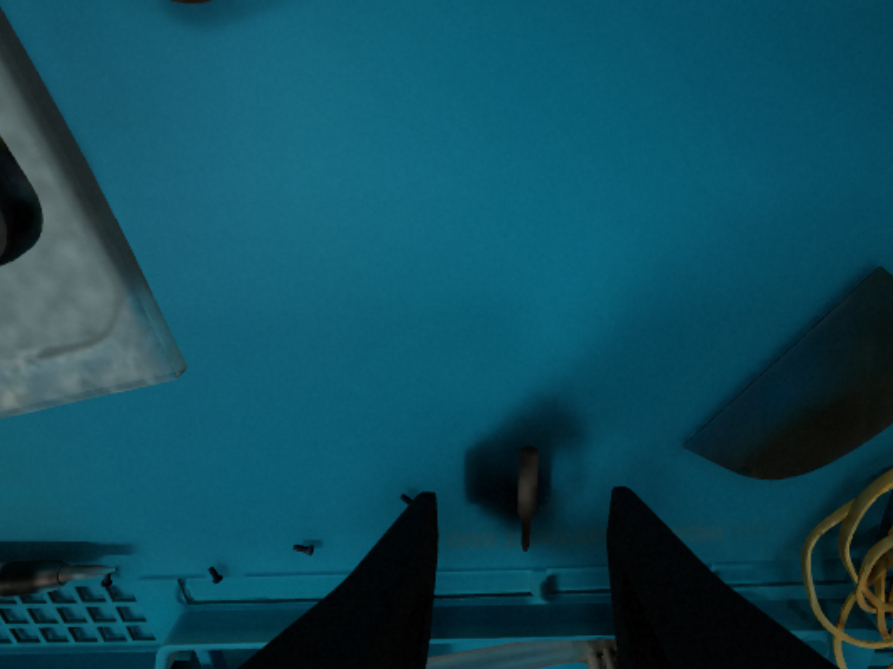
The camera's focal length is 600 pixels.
Which way should you move, and how far in each direction, so you point directly at the metal pry blade seen at (848,379)? Round it.

0.06m to the right / 0.02m up.

Which way should you move, and how far in each direction, so you point directly at the spot at (768,250)? Round it.

0.04m to the right / 0.05m up.

Which way should you move, and how far in each direction, so you point directly at the spot at (89,453)? Round it.

0.09m to the left / 0.00m up.

Which way should you move, and how far in each direction, so you point directly at the spot at (411,114)? Round it.

0.02m to the left / 0.07m up.

